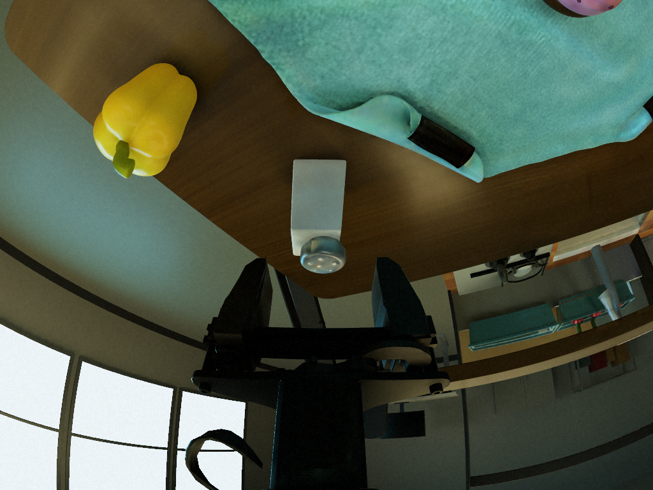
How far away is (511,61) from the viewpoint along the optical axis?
4.56 inches

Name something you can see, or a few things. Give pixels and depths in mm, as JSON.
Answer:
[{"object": "yellow bell pepper", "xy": [139, 148], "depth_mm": 111}, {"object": "white shaker", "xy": [313, 244], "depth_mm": 160}]

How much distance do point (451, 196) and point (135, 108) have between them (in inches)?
8.44

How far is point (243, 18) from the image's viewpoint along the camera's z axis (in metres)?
0.106

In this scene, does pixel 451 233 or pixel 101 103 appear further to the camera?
pixel 451 233

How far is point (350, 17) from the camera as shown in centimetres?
10.8

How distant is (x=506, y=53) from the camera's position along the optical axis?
0.370 ft

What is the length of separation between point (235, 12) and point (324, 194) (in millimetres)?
113

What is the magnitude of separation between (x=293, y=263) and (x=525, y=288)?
73.2 cm

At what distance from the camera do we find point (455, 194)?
0.698ft

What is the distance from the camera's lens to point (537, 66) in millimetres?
114

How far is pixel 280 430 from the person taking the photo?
78mm

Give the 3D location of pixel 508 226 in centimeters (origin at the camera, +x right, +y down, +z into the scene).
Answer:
(17.3, -1.8, 24.3)

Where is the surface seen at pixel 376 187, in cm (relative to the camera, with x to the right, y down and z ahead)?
(3.6, -4.2, 21.0)

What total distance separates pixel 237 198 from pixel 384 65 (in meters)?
0.145

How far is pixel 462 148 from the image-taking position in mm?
160

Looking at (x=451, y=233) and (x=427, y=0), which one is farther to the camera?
(x=451, y=233)

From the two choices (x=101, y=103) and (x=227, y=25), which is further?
(x=101, y=103)
